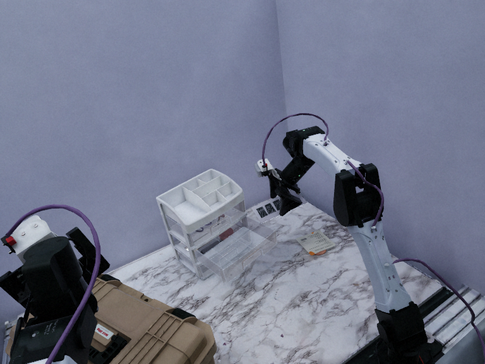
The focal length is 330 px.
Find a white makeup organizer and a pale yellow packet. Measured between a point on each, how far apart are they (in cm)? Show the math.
White makeup organizer: pixel (221, 225), depth ~ 106.7 cm
Pale yellow packet: pixel (312, 241), depth ~ 114.3 cm
Gap across the image ~ 32.1 cm
Depth gap = 114.3 - 106.7 = 7.6 cm
Total distance = sqrt(gap across the image**2 + depth gap**2) = sqrt(32.1**2 + 7.6**2) = 33.0 cm
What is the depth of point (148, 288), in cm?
107.9
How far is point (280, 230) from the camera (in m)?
1.23
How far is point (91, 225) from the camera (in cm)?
44.2
